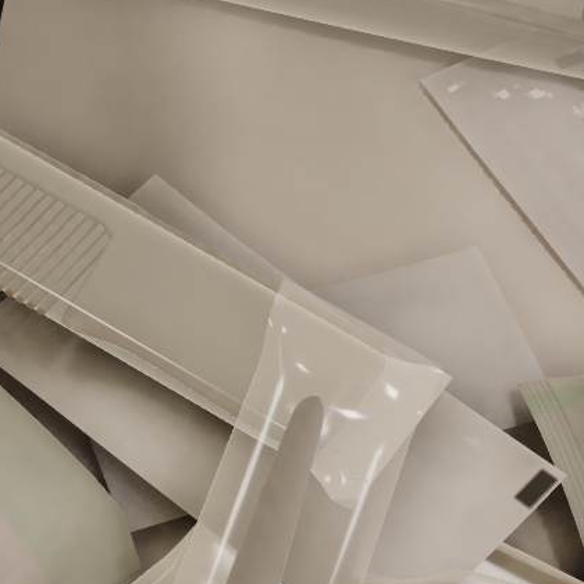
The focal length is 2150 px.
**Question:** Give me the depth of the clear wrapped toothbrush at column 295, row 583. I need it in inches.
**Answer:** About 12.7 inches

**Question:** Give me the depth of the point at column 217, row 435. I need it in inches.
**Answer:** About 13.9 inches

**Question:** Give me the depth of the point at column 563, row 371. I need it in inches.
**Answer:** About 15.0 inches

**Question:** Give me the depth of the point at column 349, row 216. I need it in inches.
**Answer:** About 15.6 inches

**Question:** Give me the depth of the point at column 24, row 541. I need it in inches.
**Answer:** About 13.1 inches

